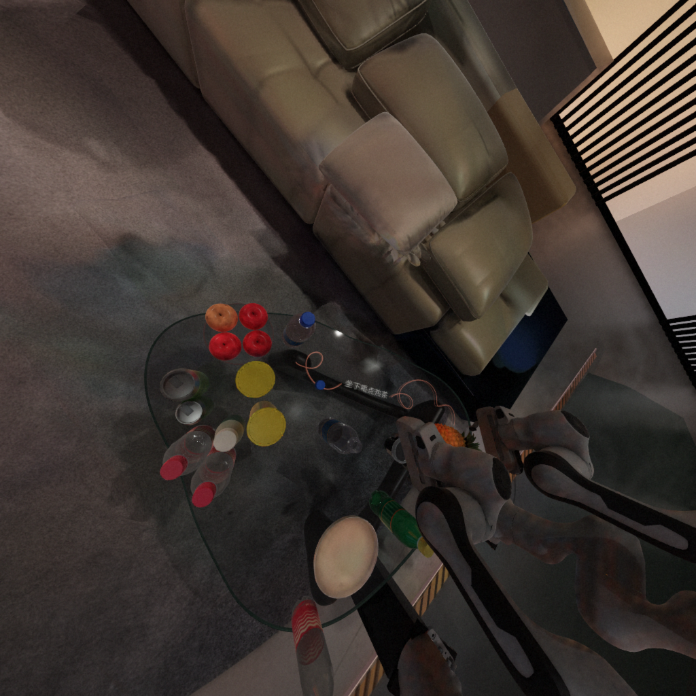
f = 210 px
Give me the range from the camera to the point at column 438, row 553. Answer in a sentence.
The point at column 438, row 553 is at a depth of 38.2 cm.
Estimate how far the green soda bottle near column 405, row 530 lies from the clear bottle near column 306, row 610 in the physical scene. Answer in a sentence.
The distance of the clear bottle near column 306, row 610 from the green soda bottle near column 405, row 530 is about 31.3 cm.
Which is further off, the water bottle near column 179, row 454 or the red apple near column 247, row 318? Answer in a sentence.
Of the water bottle near column 179, row 454 and the red apple near column 247, row 318, the one farther from the camera is the red apple.
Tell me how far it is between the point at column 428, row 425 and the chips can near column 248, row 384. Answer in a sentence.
The 3D distance between the point at column 428, row 425 and the chips can near column 248, row 384 comes to 44.8 cm.
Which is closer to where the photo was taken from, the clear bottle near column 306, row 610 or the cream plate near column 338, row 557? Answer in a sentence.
Of the clear bottle near column 306, row 610 and the cream plate near column 338, row 557, the lower depth value goes to the clear bottle.
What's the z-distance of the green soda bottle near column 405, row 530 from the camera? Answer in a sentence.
Looking through the camera, the green soda bottle near column 405, row 530 is about 51.3 cm away.
